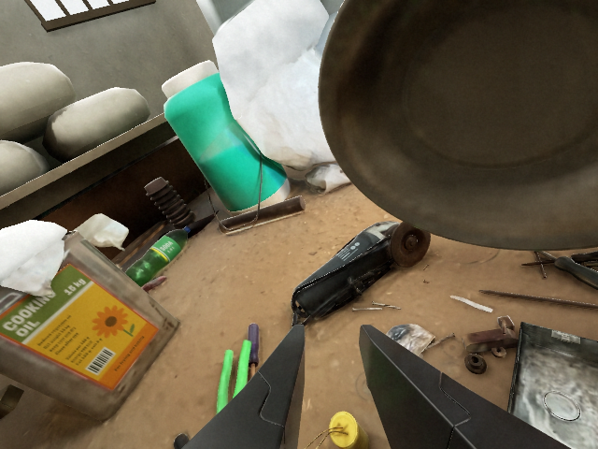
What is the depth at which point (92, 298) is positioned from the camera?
528 millimetres

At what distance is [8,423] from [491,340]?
44.04 inches

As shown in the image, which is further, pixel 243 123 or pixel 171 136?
pixel 171 136

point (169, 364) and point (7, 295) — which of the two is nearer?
point (7, 295)

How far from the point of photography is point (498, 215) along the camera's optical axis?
0.102 m

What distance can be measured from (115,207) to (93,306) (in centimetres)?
97.0

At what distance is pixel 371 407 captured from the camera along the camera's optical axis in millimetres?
364

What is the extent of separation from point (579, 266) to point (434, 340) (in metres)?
0.232

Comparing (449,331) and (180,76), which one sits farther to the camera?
(180,76)

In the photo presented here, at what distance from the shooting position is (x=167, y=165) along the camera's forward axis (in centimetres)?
145.8

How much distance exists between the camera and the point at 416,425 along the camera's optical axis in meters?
0.061

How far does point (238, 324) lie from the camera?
599mm

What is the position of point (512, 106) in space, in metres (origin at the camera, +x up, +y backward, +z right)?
(0.037, -0.081, 0.067)

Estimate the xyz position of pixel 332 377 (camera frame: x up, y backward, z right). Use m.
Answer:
(-0.247, -0.418, 0.054)

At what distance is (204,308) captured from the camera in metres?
0.700

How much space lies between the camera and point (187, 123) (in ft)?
2.645

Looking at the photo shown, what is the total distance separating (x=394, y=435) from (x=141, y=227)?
5.236ft
